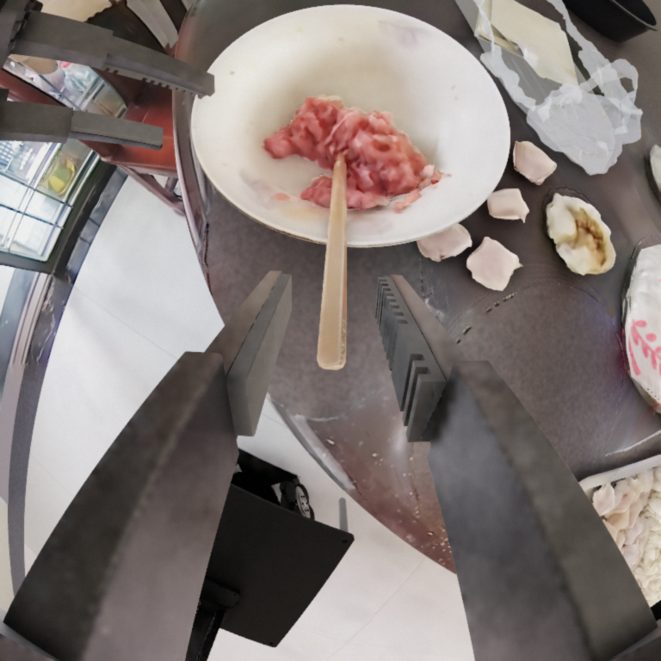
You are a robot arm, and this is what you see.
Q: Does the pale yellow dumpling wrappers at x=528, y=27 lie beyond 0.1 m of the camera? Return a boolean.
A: true
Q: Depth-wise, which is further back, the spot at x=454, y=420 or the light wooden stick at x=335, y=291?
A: Probably the light wooden stick at x=335, y=291.
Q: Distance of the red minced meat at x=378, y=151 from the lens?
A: It's roughly 0.17 m from the lens.
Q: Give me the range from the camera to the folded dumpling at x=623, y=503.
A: 0.18 m from the camera.
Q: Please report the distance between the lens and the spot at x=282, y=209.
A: I'd say 0.15 m.
